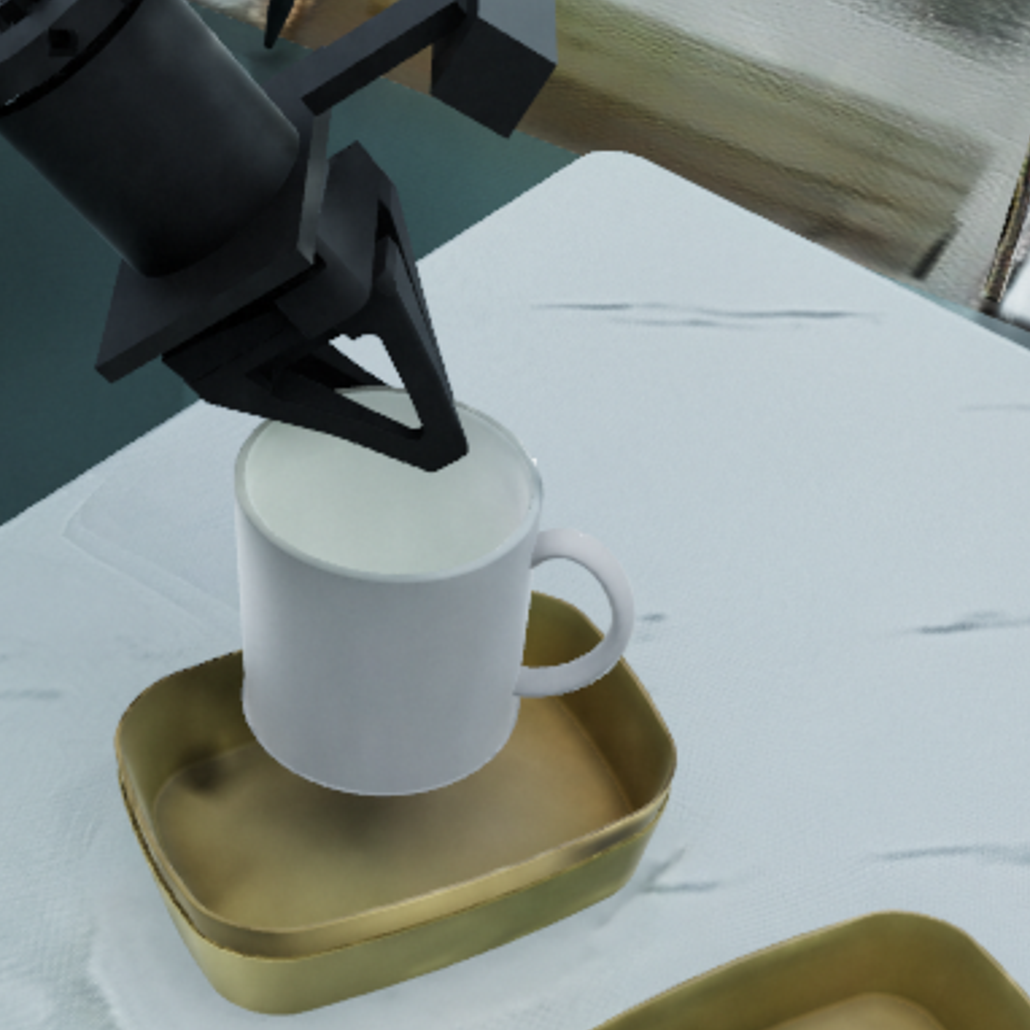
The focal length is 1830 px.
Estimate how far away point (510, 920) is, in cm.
60.1
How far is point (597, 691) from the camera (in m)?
0.658
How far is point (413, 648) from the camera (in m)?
0.512
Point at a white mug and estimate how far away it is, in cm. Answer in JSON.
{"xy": [349, 578], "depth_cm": 49.0}
